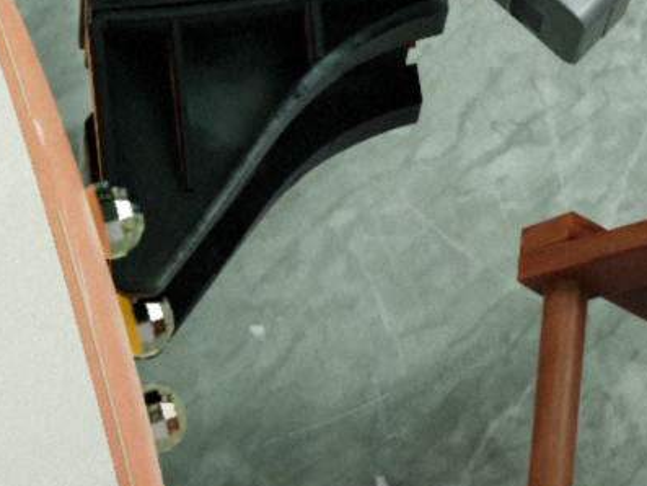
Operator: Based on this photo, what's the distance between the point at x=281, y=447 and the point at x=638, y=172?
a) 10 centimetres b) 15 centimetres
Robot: b) 15 centimetres
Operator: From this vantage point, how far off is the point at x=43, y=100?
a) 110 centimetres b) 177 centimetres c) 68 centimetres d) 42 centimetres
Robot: a) 110 centimetres
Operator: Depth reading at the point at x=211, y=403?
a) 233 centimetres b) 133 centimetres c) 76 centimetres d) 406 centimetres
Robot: b) 133 centimetres
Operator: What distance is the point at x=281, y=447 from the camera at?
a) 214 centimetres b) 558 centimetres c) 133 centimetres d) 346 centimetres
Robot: c) 133 centimetres
